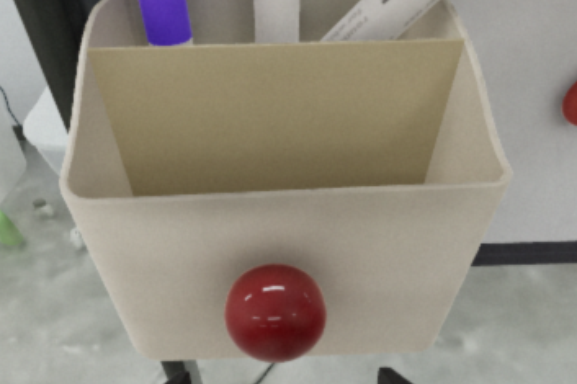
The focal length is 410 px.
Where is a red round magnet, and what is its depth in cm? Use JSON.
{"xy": [295, 312], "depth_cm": 11.0}
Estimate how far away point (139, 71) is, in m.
0.132
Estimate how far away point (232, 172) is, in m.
0.158
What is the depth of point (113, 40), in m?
0.149
